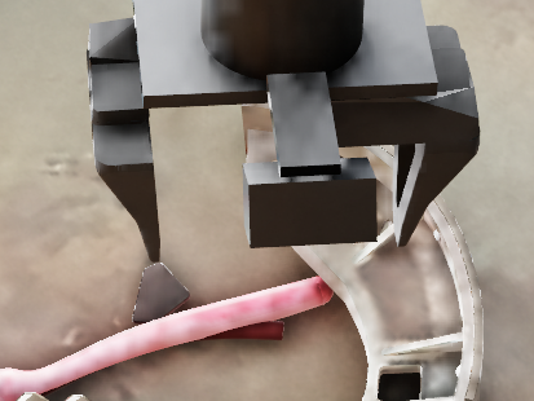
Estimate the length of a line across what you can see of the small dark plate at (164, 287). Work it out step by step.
Actual span ~ 2.3 cm
Edges: (133, 313), (175, 277)
Span in pixels = sqrt((175 - 133)**2 + (313 - 277)**2) = 55 px
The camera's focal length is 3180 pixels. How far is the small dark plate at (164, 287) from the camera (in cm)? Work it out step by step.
Distance = focal length * actual span / span in pixels = 3180 * 2.3 / 55 = 133.0 cm
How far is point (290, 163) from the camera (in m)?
1.044
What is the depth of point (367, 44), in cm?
111.5
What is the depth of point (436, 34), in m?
1.165
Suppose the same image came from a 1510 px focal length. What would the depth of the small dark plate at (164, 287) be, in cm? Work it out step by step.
Distance = focal length * actual span / span in pixels = 1510 * 2.3 / 55 = 63.1 cm
